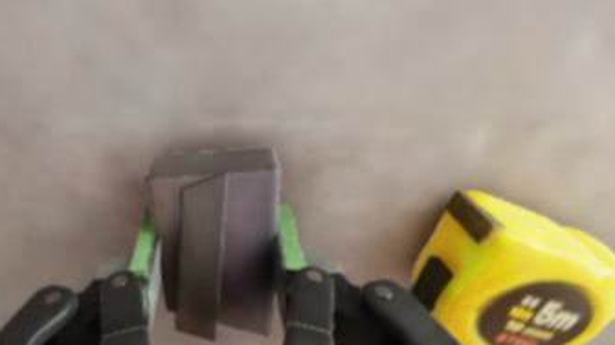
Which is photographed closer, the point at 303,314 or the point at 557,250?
the point at 303,314

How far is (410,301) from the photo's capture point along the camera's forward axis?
114mm

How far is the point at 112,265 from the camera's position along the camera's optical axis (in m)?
0.113

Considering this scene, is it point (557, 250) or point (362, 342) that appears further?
point (557, 250)

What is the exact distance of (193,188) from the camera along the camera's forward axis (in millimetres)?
119

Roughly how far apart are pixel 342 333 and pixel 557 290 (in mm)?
101

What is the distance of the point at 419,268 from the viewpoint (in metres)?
0.191

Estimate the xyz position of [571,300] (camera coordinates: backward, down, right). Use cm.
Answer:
(-17.9, 5.0, 9.5)

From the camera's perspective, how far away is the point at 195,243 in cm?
12.7

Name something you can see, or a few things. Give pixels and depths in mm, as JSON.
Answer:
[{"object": "yellow tape measure", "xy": [483, 290], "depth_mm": 170}, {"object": "dark rectangular block", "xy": [204, 270], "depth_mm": 132}]

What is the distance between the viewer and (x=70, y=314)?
91 mm

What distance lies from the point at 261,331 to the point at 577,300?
125mm

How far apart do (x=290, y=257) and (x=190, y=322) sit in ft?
0.176

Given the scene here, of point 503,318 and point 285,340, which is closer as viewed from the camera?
point 285,340

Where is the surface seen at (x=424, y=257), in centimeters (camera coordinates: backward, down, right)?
(-18.9, 3.9, 4.6)

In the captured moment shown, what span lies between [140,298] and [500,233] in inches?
5.20

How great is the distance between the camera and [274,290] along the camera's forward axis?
146mm

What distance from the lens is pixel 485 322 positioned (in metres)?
0.181
